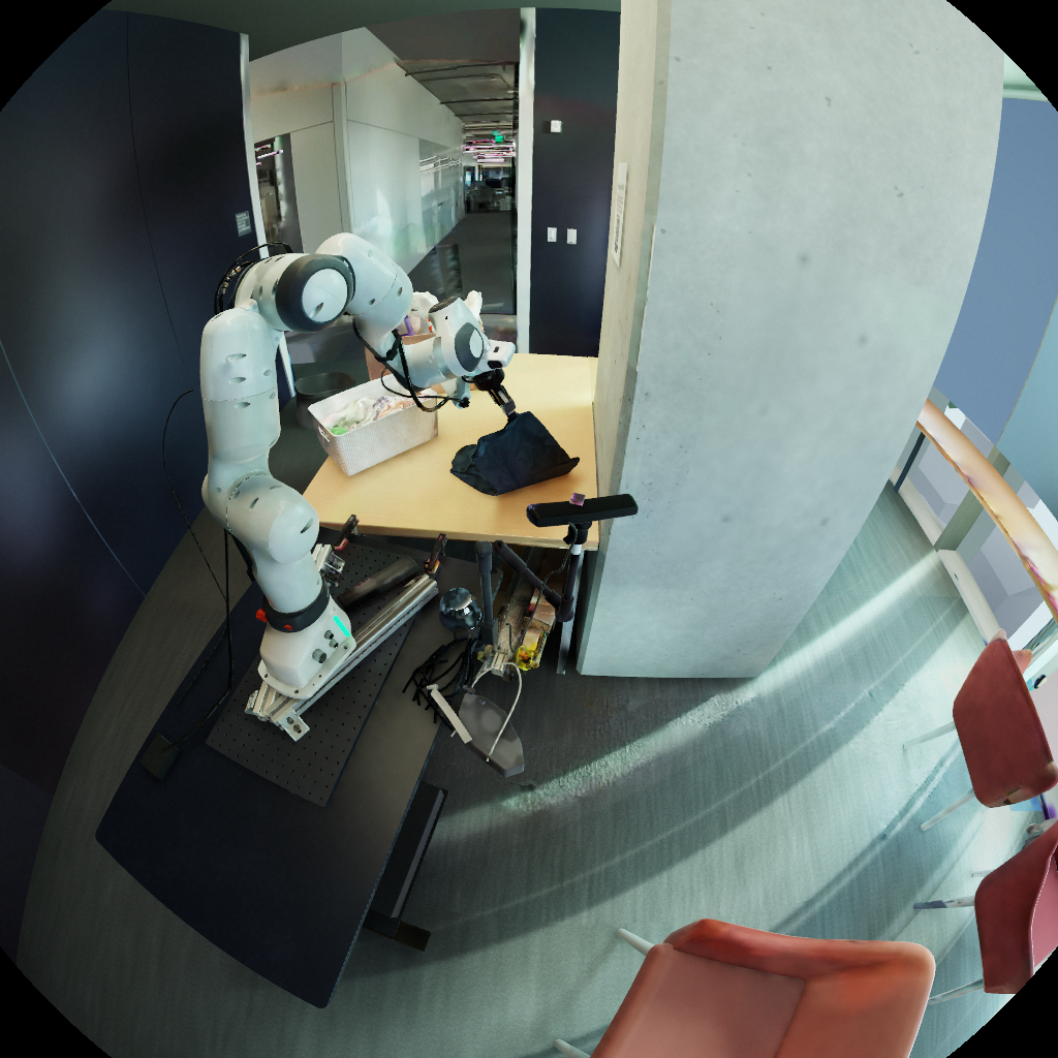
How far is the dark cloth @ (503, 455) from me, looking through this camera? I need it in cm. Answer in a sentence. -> Its depth is about 120.0cm.
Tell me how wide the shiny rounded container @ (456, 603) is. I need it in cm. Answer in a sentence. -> I'd say 8.6cm.
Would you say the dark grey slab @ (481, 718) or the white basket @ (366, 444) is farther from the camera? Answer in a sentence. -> The more distant is the white basket.
